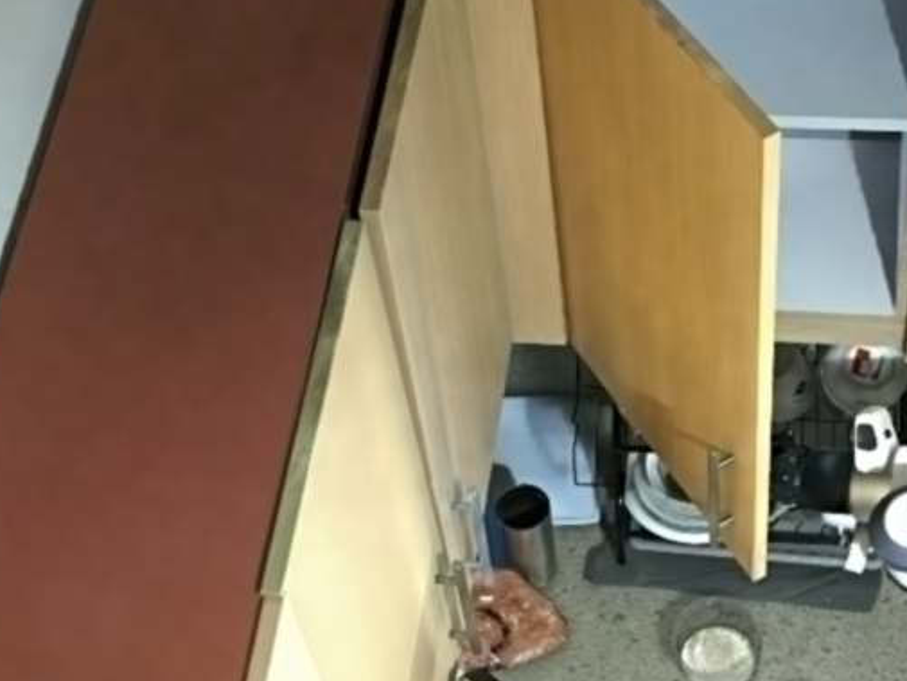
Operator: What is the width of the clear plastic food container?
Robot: 14 cm
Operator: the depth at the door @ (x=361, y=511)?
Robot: 177 cm
